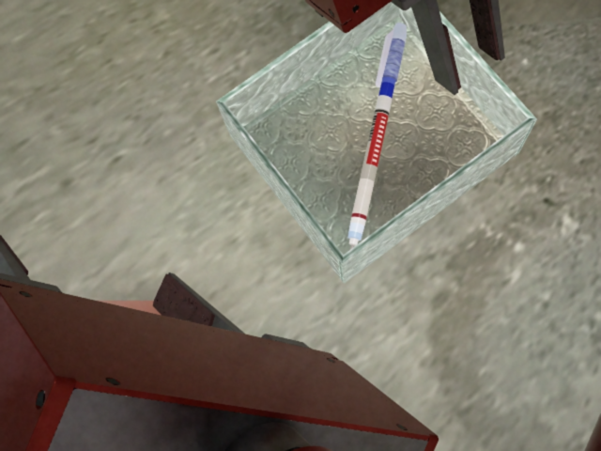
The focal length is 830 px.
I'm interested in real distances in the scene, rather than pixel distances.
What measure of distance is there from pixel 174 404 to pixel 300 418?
1.97 inches

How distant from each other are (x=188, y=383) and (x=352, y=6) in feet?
0.793

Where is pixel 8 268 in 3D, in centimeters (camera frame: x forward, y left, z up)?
(33.8, 11.9, -1.7)

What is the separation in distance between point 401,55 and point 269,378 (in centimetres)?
33.3

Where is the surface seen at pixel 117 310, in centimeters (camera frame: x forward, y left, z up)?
(30.4, 6.7, -3.1)

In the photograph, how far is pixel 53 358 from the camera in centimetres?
23.6

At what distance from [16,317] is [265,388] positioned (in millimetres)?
88

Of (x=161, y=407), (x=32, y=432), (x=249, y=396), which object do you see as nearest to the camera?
(x=32, y=432)

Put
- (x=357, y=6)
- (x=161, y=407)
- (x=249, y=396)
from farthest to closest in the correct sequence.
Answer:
(x=357, y=6) → (x=249, y=396) → (x=161, y=407)

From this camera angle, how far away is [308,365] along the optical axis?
34.4cm

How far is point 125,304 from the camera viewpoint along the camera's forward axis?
54.9cm

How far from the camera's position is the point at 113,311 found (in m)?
0.301

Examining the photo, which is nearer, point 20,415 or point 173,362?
point 20,415

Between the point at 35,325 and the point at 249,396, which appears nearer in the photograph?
the point at 35,325

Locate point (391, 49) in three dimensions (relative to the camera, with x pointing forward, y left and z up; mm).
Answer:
(576, -63, 122)

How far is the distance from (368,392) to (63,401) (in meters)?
0.150

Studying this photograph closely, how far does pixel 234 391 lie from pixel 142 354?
32 millimetres

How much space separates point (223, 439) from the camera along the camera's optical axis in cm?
26.3

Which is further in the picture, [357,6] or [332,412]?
[357,6]

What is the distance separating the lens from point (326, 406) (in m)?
0.301

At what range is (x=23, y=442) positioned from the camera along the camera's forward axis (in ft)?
0.748

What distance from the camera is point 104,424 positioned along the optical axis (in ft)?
0.777

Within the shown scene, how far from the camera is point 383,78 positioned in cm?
57.3
